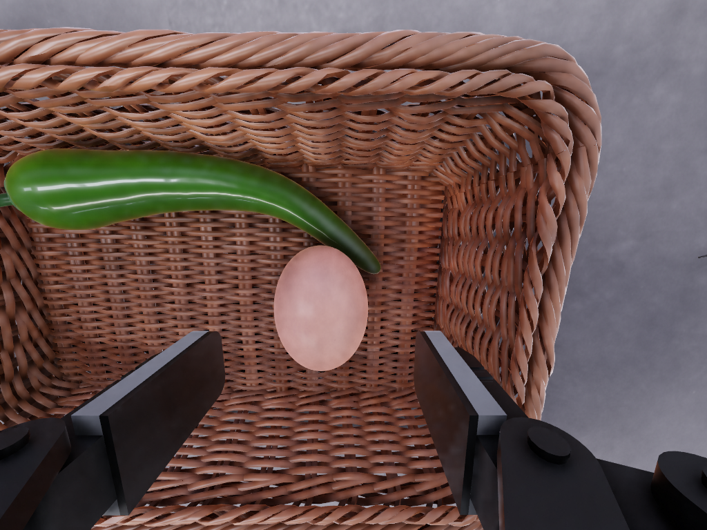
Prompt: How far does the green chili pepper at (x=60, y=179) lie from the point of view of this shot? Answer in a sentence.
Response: The image puts the green chili pepper at (x=60, y=179) at a depth of 98 mm.

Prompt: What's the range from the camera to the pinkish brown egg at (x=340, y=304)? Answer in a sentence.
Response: The camera sees the pinkish brown egg at (x=340, y=304) at a depth of 101 mm.

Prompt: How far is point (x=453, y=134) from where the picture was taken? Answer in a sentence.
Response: From the lens, point (x=453, y=134) is about 105 mm away.

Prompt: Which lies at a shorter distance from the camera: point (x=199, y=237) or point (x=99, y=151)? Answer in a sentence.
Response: Of point (x=199, y=237) and point (x=99, y=151), the camera is closer to point (x=99, y=151).

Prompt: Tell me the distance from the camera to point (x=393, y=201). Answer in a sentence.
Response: The camera sees point (x=393, y=201) at a depth of 135 mm.

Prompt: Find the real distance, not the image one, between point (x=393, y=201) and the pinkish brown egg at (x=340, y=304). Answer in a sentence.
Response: As the crow flies, point (x=393, y=201) to the pinkish brown egg at (x=340, y=304) is 66 mm.

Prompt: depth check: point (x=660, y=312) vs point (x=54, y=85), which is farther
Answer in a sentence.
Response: Of the pair point (x=660, y=312) and point (x=54, y=85), the one farther out is point (x=660, y=312).

